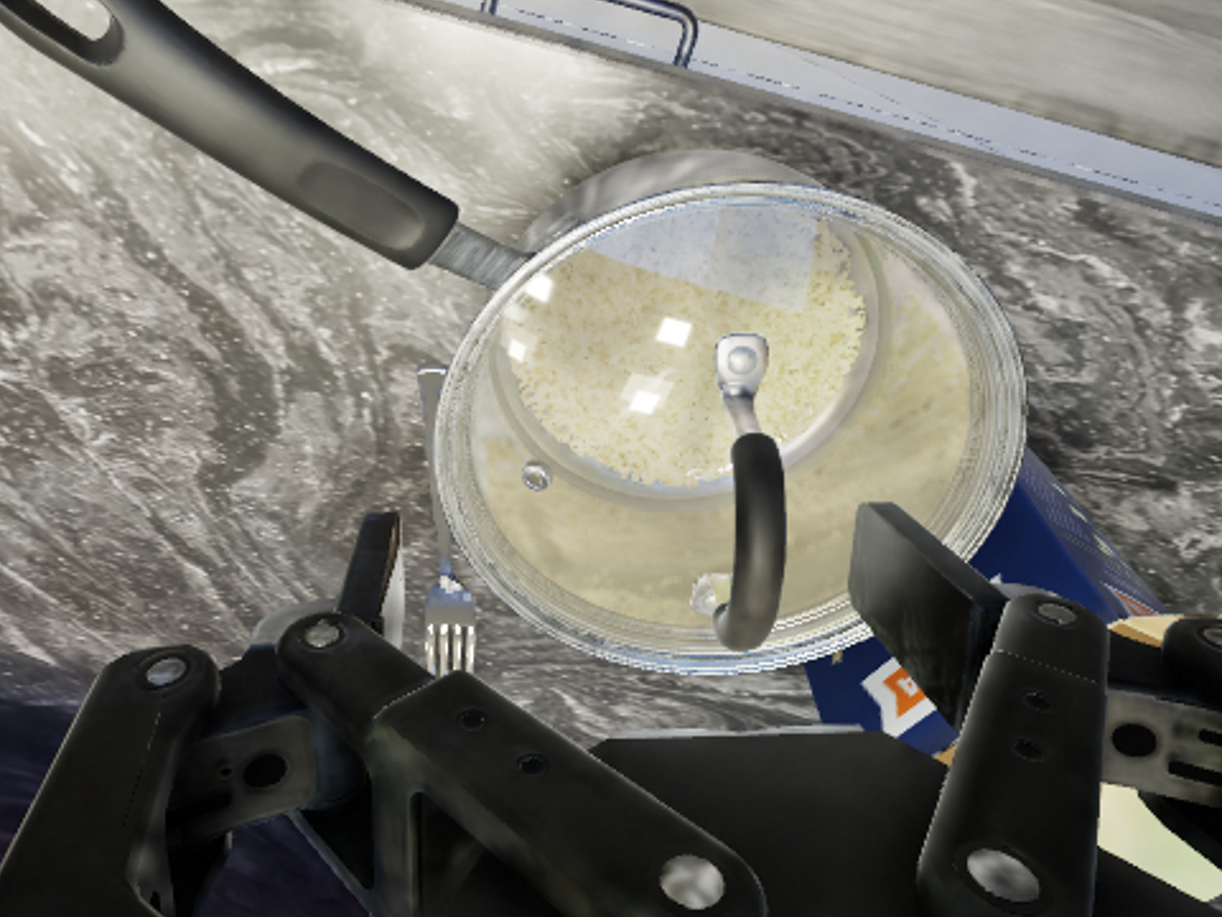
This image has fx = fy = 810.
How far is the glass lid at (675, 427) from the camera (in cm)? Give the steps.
True size ≈ 16.6 cm
Edge pixels: (448, 427), (1008, 427)
Size in the image = 1008 − 448 = 560 px
Depth = focal length × true size / size in the image = 810 × 16.6 / 560 = 24.0 cm
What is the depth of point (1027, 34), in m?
1.07
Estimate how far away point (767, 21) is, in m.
1.08
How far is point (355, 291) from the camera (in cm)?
33.9
